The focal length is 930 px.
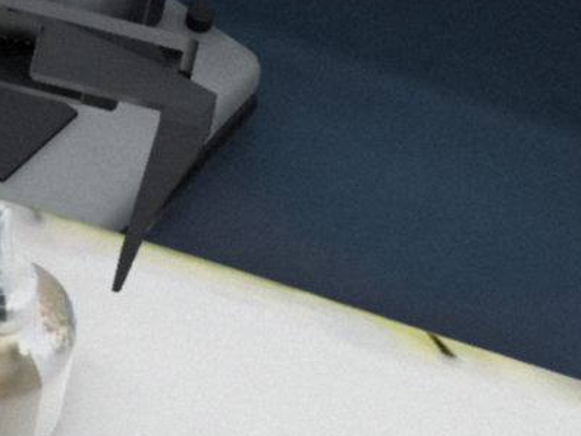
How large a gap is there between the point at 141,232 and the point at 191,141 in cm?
4.2

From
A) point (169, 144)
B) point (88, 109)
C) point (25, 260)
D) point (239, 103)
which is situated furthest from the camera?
point (239, 103)

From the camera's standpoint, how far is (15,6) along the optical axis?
34.0 cm

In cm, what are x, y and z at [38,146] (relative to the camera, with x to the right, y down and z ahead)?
(-32.3, -9.2, 116.7)

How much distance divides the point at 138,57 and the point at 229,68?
999mm

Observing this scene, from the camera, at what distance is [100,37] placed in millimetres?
345

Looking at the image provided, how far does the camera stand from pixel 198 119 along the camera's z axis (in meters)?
0.350

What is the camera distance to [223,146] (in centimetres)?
140.8

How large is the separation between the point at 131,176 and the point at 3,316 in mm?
886

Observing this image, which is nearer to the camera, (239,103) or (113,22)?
(113,22)

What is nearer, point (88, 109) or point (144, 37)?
point (144, 37)

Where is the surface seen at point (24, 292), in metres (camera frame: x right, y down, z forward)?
(-0.094, 0.026, 0.321)

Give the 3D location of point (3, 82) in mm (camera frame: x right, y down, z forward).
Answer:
(-122, -57, 387)

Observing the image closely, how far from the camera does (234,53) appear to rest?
1353 millimetres

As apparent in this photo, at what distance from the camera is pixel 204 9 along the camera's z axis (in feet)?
4.400

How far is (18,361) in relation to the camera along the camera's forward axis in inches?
13.19

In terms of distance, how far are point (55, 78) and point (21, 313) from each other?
0.088 meters

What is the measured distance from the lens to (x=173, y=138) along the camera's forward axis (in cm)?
35.0

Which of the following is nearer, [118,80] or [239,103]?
[118,80]

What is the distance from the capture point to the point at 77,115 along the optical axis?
121.4 cm

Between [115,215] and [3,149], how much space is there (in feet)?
0.533

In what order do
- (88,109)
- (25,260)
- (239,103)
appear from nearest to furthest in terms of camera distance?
(25,260) → (88,109) → (239,103)

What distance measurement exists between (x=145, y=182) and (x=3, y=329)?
0.253ft
